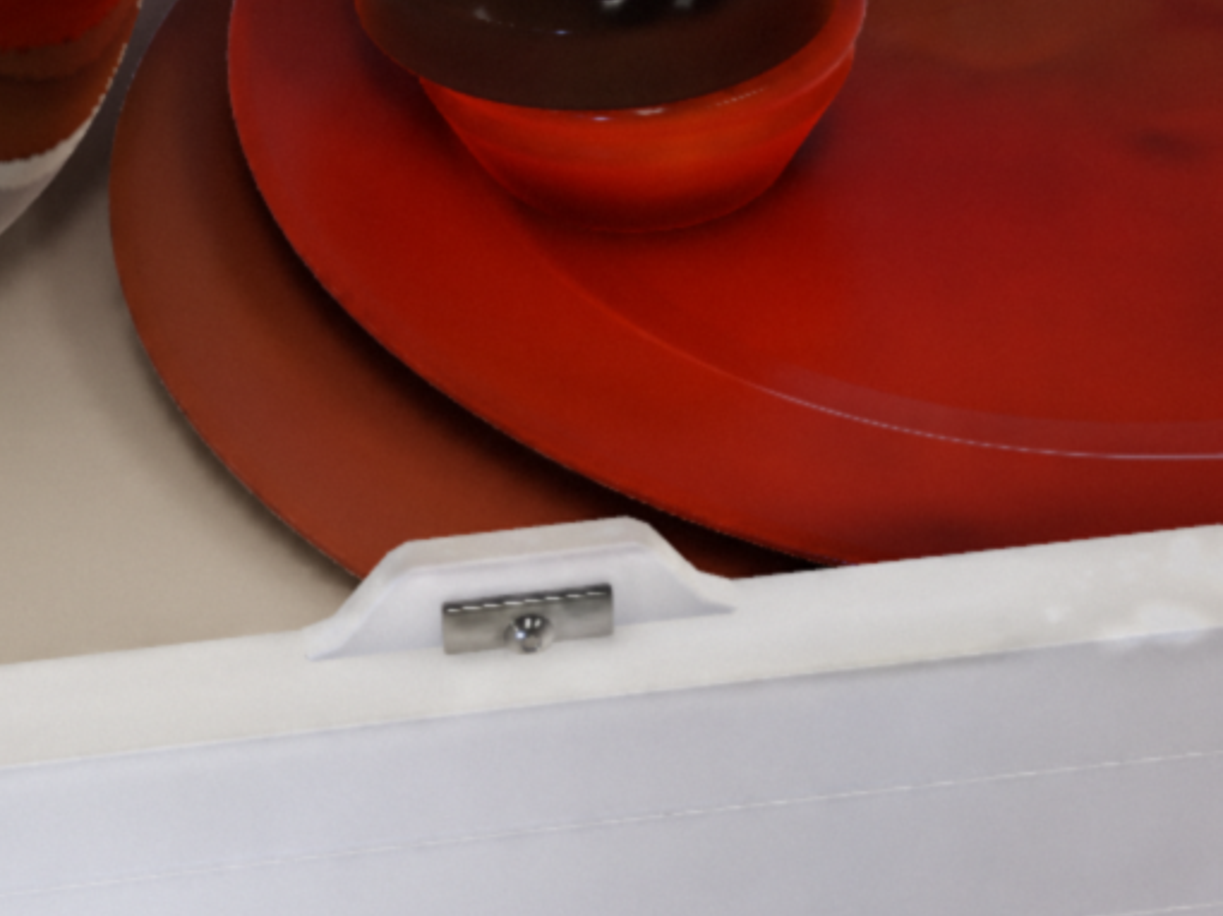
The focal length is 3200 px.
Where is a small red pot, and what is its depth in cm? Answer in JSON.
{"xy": [711, 147], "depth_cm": 44.6}
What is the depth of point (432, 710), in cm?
33.5
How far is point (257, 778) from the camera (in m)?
0.34
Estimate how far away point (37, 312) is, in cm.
47.0
